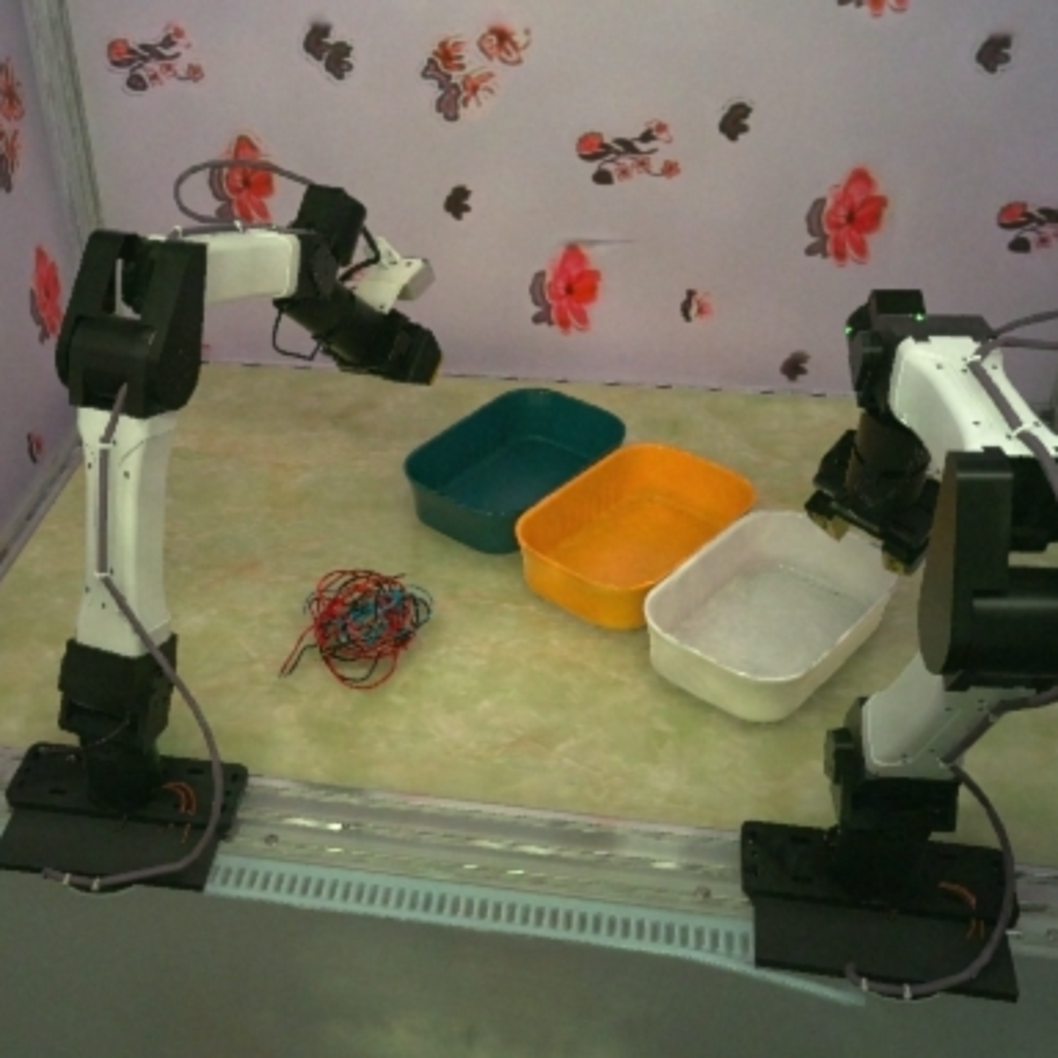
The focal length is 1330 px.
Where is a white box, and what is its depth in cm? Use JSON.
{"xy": [731, 621], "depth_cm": 129.4}
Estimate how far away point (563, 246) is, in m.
1.62
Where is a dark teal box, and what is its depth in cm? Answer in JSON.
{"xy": [480, 450], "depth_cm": 152.9}
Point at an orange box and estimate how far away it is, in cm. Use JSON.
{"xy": [593, 568], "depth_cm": 136.9}
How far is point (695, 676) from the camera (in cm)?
119.3
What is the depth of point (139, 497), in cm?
101.4
